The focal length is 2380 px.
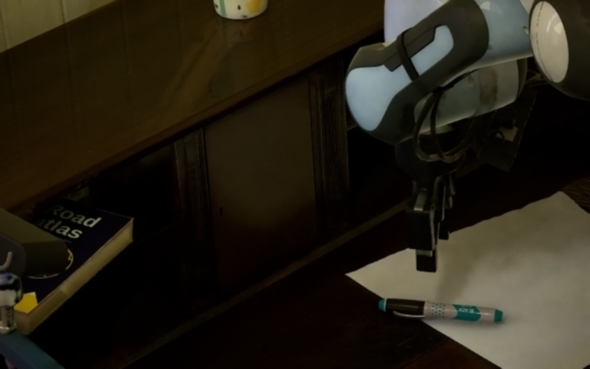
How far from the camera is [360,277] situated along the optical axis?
106.95 inches

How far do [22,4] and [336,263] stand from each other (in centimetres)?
46.6

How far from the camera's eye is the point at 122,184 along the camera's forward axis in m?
2.66

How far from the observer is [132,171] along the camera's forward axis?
2638 millimetres

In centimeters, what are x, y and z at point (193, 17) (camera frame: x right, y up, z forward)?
(-11.7, 19.2, 273.0)

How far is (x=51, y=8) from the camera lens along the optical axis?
9.023ft

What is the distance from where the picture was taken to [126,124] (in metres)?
2.54

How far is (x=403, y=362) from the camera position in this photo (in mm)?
2583

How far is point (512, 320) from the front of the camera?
8.630ft

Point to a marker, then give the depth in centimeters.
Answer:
[488,317], 261.9 centimeters

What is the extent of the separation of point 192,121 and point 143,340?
263 mm

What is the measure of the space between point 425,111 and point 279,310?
0.48 m

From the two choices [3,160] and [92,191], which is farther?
[92,191]

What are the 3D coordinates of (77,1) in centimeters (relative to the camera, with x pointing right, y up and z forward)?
(-25.4, 21.3, 277.4)

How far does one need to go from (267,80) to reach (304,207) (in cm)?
20.2

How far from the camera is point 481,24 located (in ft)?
7.05

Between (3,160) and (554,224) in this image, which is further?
(554,224)

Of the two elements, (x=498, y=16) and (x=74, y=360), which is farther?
(x=74, y=360)
